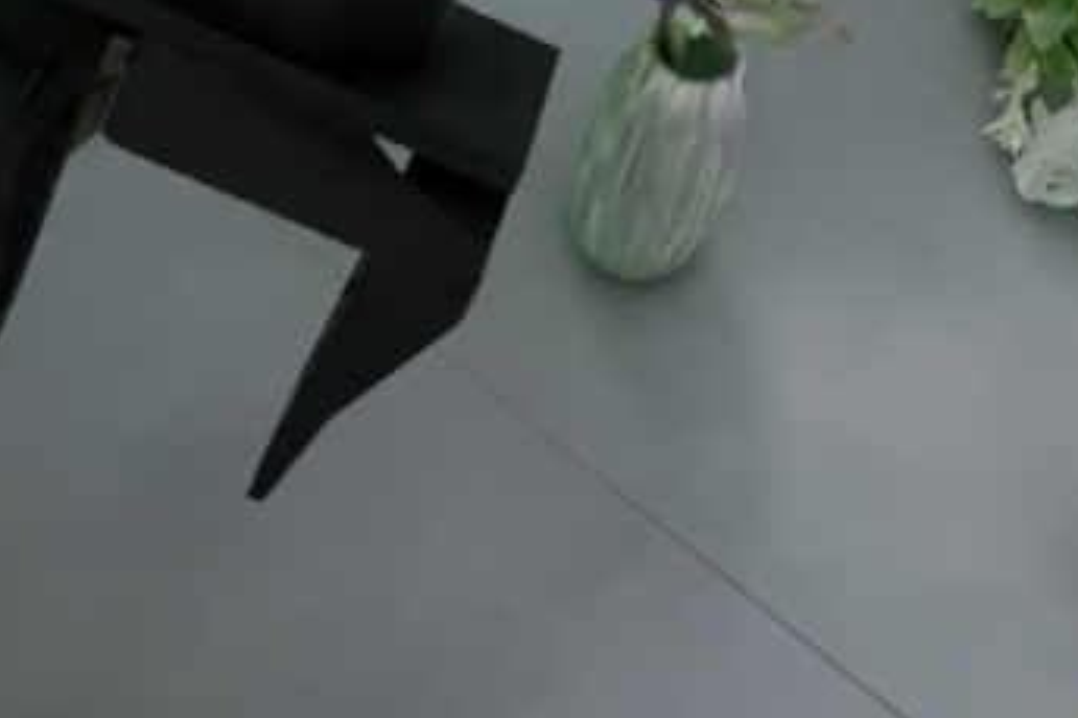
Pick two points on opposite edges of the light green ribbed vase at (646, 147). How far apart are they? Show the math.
True size ≈ 5.6 cm
Endpoints: (586, 133), (732, 169)
Size in the image = √((732 - 586)² + (169 - 133)²) = 150 px
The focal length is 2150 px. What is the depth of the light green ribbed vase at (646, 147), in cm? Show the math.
Depth = focal length × true size / size in the image = 2150 × 5.6 / 150 = 80.3 cm
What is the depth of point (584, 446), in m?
0.80
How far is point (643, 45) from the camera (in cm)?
75.1
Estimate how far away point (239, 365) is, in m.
0.79
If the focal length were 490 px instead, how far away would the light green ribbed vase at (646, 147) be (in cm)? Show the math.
Depth = focal length × true size / size in the image = 490 × 5.6 / 150 = 18.3 cm
